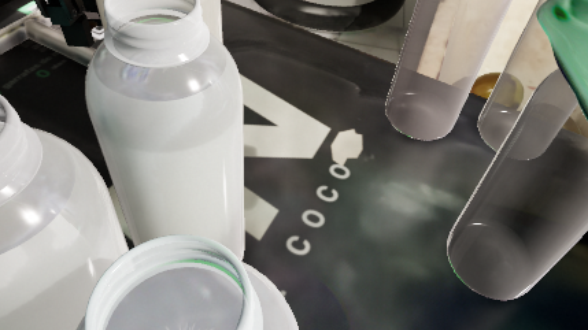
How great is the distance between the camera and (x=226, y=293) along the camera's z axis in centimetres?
14.6

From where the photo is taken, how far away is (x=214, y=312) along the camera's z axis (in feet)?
0.47

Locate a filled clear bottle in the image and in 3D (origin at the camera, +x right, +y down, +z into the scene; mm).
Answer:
(192,171), at (-44, 3, 218)

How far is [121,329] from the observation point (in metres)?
0.14

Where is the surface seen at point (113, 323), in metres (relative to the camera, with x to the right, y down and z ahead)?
(-0.049, 0.043, 0.139)

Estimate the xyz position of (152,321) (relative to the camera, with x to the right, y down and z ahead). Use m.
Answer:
(-0.039, 0.043, 0.140)

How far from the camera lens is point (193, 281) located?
5.83 inches

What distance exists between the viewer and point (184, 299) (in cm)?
14.4

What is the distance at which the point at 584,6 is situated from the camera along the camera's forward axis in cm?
18.5

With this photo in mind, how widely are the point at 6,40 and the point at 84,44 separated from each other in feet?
0.56

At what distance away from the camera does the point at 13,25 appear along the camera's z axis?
0.46 m

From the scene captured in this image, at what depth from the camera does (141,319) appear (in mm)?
140
